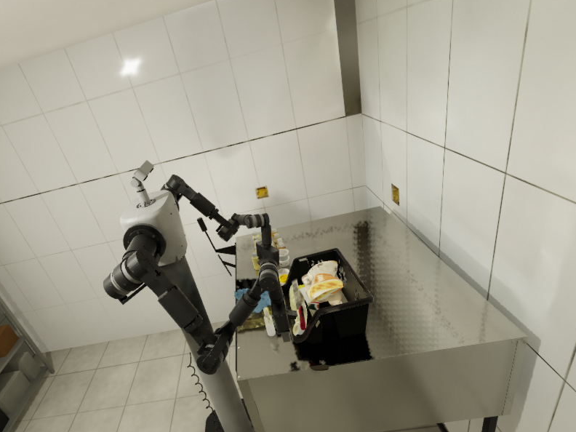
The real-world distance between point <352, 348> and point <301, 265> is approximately 1.3 ft.
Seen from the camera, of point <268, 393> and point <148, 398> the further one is point <148, 398>.
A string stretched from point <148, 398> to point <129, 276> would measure 6.9 ft.
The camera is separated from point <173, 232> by 4.4 ft.
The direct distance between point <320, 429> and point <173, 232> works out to 3.3 ft.
